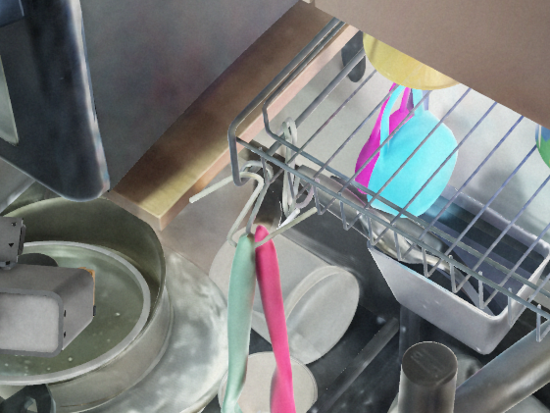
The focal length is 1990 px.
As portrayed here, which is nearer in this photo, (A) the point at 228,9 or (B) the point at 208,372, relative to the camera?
(A) the point at 228,9

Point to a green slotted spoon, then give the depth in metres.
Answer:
[246, 250], 1.257 metres

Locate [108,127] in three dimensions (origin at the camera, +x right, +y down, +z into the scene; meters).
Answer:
(-0.103, -0.049, 1.238)

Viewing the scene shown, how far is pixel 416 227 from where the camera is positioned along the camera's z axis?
1.457 metres

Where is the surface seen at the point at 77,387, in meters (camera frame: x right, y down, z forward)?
(-0.156, 0.143, 1.579)

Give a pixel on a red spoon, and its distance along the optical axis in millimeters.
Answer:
[270, 295], 1296 millimeters

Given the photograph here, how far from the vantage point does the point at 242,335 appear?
1.327 m

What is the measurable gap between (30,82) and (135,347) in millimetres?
436

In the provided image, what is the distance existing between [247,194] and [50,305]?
0.316 m

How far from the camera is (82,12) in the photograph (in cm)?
116.1

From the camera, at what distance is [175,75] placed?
1.274 meters

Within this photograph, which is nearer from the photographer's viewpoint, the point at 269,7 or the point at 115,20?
the point at 115,20

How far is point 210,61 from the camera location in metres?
1.302

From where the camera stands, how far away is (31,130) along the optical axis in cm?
123.5

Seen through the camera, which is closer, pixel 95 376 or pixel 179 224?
pixel 95 376

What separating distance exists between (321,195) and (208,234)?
28.8cm

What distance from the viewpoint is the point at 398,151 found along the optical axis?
1.366 m

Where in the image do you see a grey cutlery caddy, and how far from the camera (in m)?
(474, 324), 1.440 m

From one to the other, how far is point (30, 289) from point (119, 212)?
25.2cm

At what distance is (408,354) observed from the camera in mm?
1183
